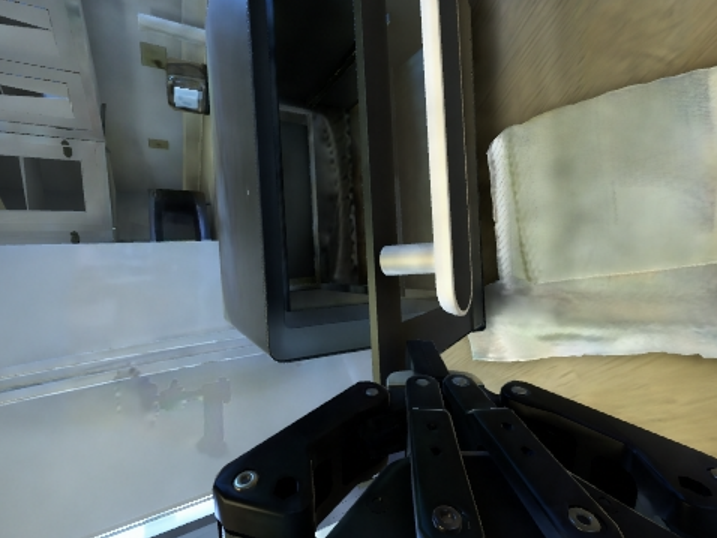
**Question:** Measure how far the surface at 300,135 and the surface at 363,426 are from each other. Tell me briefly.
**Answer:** approx 16.2 inches

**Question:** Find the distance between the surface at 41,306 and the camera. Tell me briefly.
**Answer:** Somewhere near 41.8 inches.

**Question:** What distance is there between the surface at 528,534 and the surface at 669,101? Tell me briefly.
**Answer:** roughly 9.5 inches

